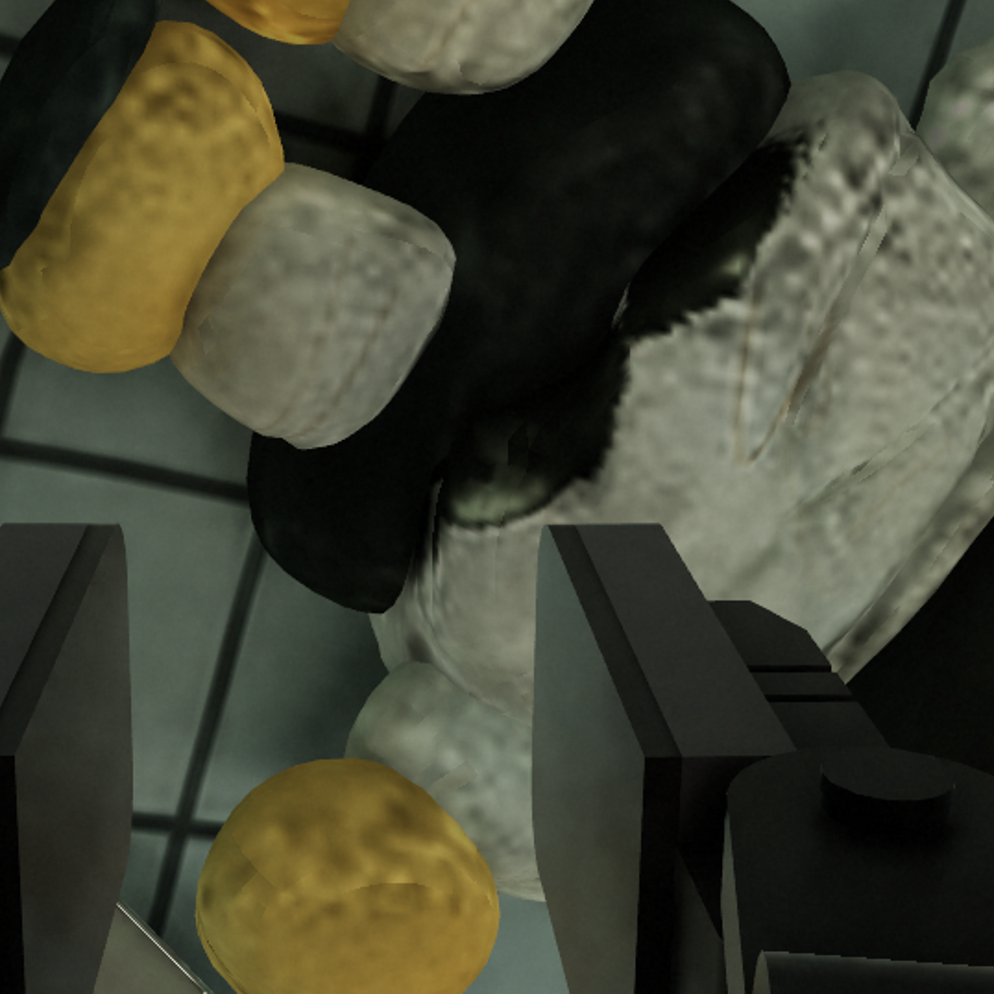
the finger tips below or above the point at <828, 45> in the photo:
below
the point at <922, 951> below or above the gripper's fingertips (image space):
below
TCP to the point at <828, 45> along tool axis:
16cm
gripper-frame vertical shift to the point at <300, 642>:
down: 5cm
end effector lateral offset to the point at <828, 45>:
right: 6cm
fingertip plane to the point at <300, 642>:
14cm
